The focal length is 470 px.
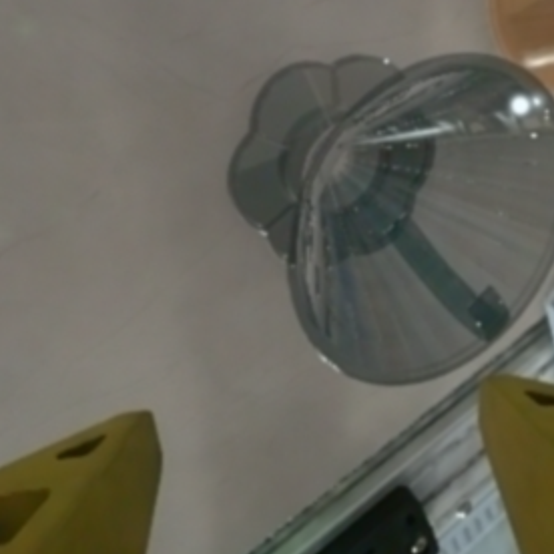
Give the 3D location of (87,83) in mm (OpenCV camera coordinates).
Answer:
(-65, -70, 159)

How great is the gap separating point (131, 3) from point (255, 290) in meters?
0.129

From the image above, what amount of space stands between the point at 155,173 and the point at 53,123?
3.8 centimetres

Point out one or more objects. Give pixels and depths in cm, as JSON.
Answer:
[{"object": "grey dripper", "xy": [474, 161], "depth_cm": 16.5}]

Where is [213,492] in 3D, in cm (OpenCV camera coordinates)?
(-2.7, 9.6, 27.5)

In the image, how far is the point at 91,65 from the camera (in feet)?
0.513

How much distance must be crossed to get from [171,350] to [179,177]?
3.05 inches

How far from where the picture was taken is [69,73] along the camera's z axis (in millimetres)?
156

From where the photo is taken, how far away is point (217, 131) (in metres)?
0.182

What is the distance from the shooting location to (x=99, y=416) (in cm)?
22.8

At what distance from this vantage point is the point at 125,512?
0.084m

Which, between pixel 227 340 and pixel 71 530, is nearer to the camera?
pixel 71 530

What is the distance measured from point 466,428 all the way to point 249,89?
273 mm

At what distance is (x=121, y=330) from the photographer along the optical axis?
0.694 ft

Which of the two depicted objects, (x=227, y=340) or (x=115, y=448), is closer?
(x=115, y=448)

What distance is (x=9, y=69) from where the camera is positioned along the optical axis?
0.492ft

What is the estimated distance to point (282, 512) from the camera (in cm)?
30.2
